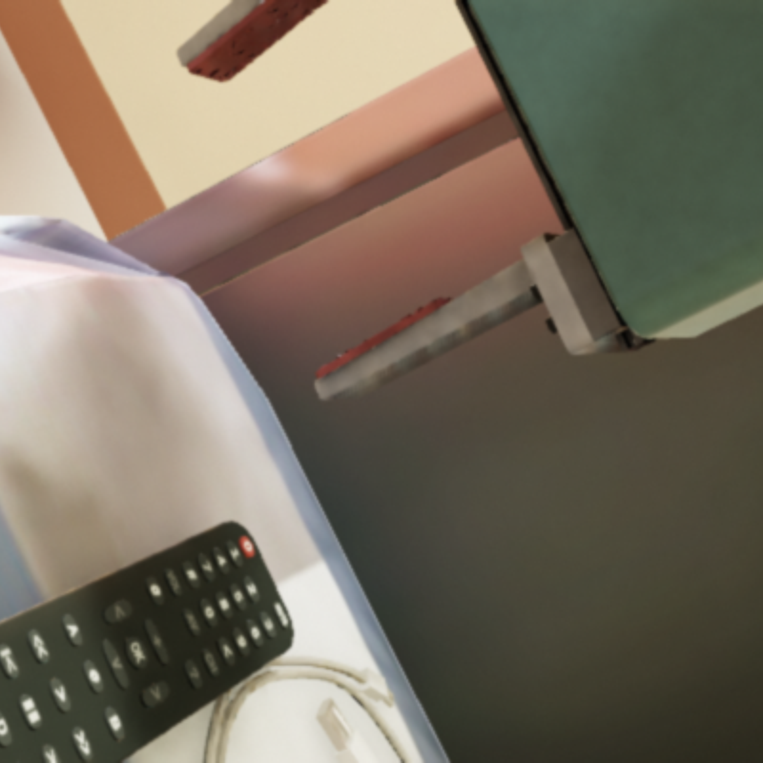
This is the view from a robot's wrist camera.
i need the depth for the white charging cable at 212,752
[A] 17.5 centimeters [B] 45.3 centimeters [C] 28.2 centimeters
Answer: [B]
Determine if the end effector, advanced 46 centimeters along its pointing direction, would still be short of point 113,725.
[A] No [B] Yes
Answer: [A]
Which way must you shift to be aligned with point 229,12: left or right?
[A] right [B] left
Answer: [B]
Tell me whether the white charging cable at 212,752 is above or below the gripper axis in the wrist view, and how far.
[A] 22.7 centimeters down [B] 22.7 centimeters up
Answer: [A]
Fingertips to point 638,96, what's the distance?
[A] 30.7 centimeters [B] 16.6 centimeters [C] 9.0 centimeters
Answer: [B]
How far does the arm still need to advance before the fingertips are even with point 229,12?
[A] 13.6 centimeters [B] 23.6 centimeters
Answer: [B]
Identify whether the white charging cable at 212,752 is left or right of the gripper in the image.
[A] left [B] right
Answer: [A]
